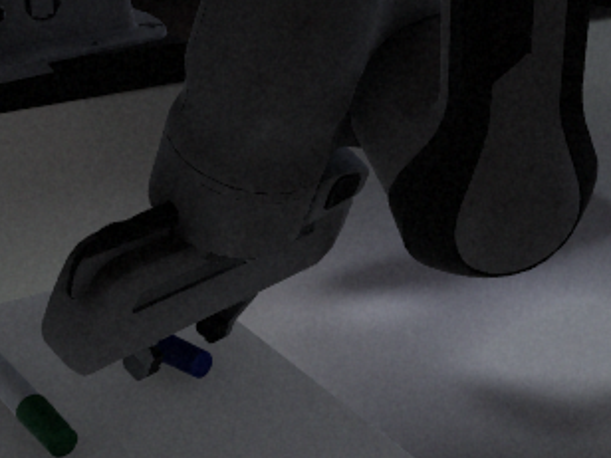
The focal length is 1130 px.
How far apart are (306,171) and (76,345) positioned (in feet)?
0.487

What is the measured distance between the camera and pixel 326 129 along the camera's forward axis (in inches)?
22.21

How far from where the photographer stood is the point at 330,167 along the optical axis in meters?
0.626

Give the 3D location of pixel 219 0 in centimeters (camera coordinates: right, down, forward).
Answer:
(-4.0, -10.7, 52.4)

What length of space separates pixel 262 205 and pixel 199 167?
0.038m

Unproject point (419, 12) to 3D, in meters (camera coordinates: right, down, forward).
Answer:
(0.057, -0.108, 0.557)

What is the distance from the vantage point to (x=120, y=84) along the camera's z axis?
0.698 m

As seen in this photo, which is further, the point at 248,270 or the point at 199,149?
the point at 248,270

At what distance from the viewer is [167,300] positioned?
2.015 ft

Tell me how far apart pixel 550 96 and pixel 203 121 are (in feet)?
0.571

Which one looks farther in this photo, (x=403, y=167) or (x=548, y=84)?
(x=403, y=167)

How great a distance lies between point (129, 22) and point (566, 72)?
1.119ft

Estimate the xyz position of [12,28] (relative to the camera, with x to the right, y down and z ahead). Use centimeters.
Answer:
(-17.4, -12.0, 67.3)

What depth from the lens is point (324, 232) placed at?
70.3 centimetres

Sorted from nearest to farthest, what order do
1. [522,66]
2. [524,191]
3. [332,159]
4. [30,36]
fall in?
[522,66]
[524,191]
[332,159]
[30,36]

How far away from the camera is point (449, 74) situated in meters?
0.480

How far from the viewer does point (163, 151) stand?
0.590 metres

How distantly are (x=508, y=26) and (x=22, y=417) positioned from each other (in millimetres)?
355

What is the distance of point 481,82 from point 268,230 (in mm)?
164

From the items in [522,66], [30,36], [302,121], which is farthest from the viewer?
[30,36]

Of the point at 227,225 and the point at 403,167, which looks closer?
the point at 403,167

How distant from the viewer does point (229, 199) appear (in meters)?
0.572

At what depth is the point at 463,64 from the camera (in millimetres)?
468
